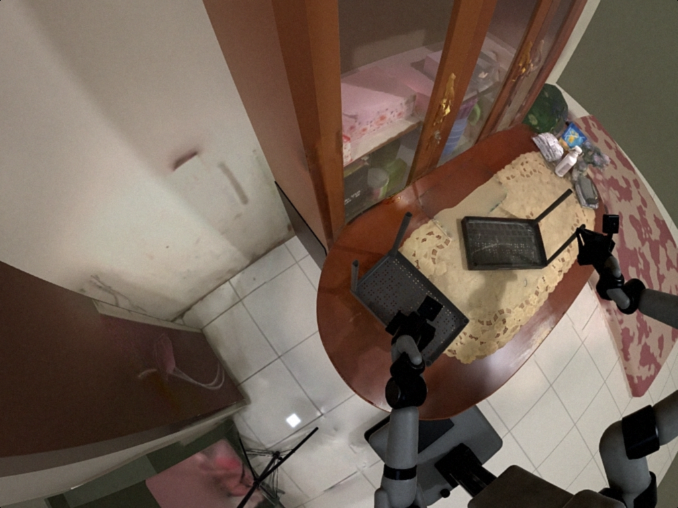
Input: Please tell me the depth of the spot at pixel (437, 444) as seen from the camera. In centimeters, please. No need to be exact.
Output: Roughly 101 cm.
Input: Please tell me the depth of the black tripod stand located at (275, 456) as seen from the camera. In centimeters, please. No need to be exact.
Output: Roughly 111 cm.
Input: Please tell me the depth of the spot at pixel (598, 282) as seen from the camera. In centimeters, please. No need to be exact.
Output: Roughly 45 cm.
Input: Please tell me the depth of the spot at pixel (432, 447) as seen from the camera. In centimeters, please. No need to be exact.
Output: Roughly 100 cm.
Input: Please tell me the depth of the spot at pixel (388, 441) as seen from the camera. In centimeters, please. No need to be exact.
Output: Roughly 46 cm.
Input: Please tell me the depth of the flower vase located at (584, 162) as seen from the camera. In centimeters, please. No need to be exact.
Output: Roughly 85 cm.
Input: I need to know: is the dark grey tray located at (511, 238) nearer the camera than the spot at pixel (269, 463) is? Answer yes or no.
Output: Yes.
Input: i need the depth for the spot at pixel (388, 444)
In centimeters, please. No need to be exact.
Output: Roughly 45 cm.
